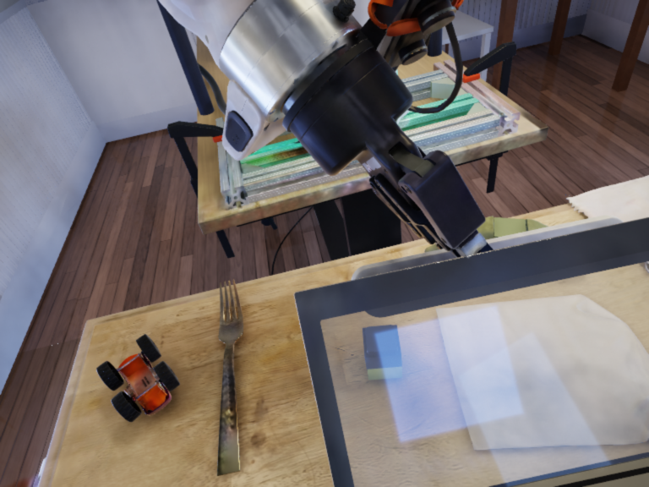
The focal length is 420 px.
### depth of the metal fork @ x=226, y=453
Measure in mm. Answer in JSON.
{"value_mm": 362}

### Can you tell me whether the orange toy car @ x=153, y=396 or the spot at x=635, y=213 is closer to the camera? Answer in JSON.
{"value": "orange toy car @ x=153, y=396"}

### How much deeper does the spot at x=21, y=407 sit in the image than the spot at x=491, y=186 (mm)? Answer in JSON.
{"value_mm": 492}

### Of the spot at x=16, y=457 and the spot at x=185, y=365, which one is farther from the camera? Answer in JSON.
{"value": "spot at x=16, y=457"}

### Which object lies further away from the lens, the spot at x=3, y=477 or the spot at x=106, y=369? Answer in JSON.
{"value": "spot at x=3, y=477"}

